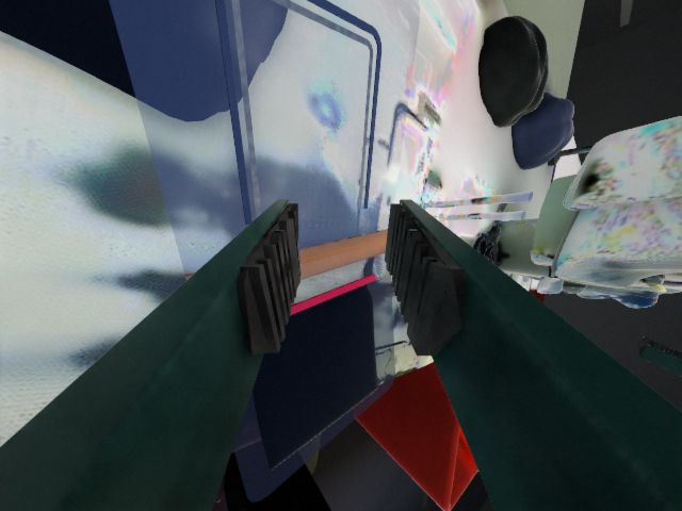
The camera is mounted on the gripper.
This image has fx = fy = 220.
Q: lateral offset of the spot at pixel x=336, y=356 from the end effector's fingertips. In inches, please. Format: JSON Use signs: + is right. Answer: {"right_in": -0.2}
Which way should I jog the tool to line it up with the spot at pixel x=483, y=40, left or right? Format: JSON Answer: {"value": "right"}
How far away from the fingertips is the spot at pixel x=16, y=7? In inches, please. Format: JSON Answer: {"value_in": 5.7}
